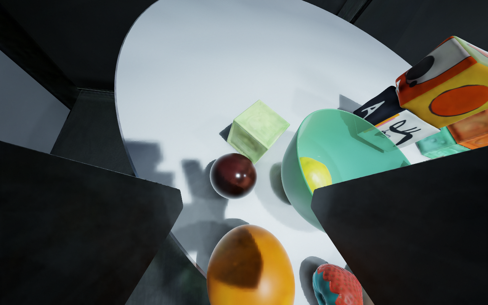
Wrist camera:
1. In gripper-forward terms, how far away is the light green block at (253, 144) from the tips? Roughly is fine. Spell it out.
eleven centimetres
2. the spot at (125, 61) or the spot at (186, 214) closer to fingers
the spot at (186, 214)
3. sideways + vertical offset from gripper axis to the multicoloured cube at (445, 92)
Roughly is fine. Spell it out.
right: twenty-seven centimetres; up: six centimetres
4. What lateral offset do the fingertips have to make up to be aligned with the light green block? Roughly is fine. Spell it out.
right: one centimetre
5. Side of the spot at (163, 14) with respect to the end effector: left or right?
left
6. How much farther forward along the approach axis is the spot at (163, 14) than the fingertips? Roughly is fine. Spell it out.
thirty-three centimetres
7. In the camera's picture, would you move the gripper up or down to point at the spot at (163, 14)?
up
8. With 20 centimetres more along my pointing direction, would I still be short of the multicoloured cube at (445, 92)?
nope
